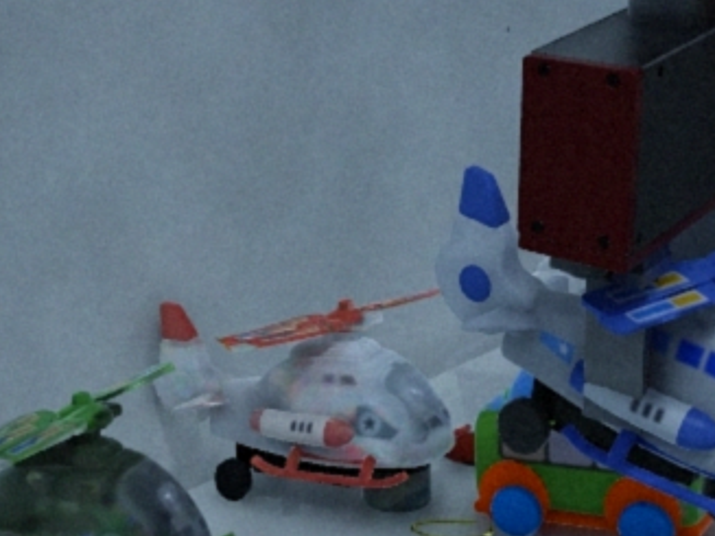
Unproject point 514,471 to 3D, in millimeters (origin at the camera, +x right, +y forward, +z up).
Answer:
(81, 816, -105)

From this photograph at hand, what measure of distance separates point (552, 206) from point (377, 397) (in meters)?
0.29

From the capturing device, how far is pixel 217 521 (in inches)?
33.73

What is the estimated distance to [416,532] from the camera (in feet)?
2.71

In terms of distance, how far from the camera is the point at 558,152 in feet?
1.80

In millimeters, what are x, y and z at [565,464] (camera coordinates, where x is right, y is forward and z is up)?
(105, 806, -100)

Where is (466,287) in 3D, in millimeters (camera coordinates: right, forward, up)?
(47, 681, -8)

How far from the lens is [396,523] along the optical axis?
843 mm

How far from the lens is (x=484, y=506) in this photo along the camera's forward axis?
0.83 m

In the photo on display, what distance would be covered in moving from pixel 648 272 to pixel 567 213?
0.138ft

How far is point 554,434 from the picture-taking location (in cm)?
80.7

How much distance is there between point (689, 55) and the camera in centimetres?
55.5

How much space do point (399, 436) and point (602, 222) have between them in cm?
30.8

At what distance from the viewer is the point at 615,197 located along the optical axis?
0.54 m

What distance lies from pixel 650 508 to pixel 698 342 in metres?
0.20

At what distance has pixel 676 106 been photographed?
55.5 cm
